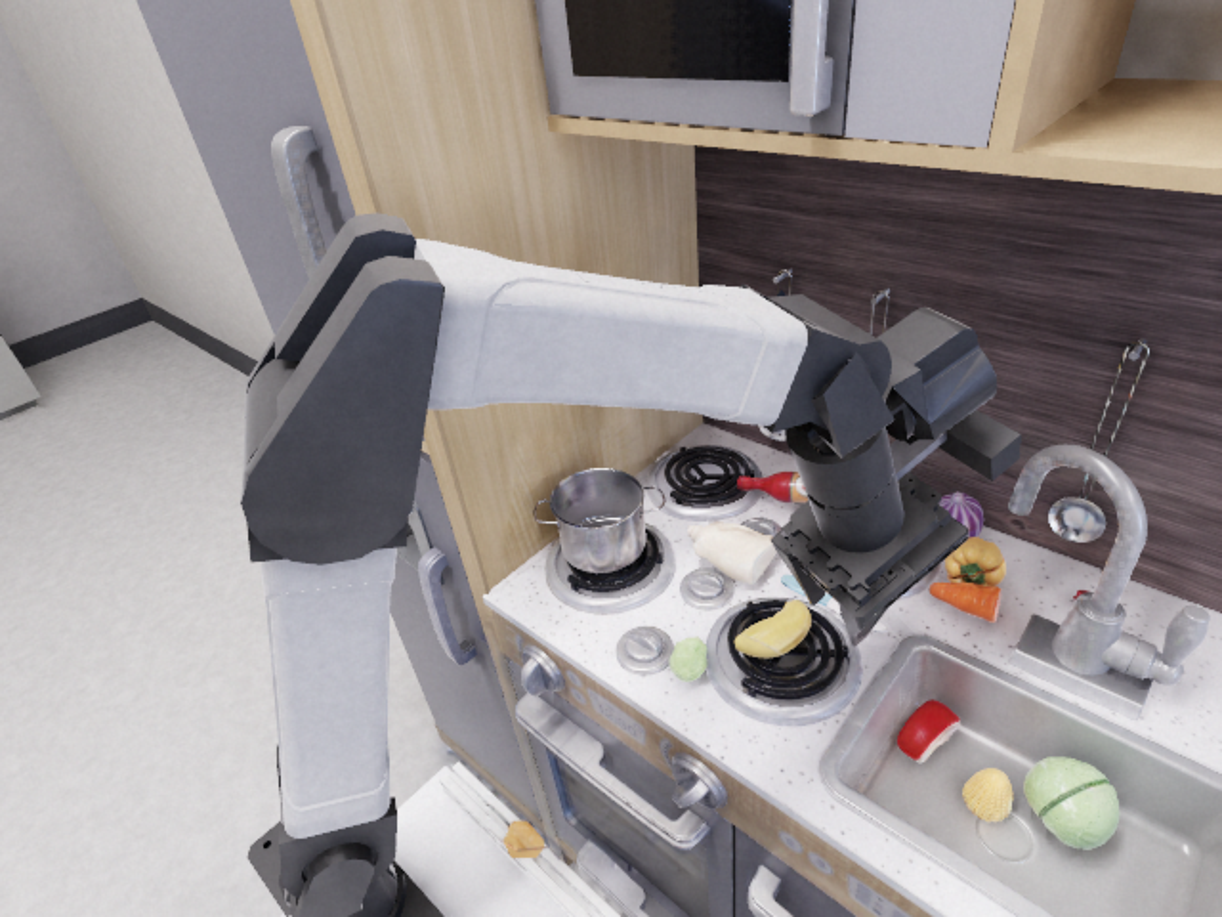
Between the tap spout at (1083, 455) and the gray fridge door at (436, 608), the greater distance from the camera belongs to the gray fridge door.
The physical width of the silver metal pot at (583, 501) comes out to 10.6 cm.
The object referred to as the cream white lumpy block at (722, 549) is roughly 8.8 cm long.
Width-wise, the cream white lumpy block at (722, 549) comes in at 5.3 cm.
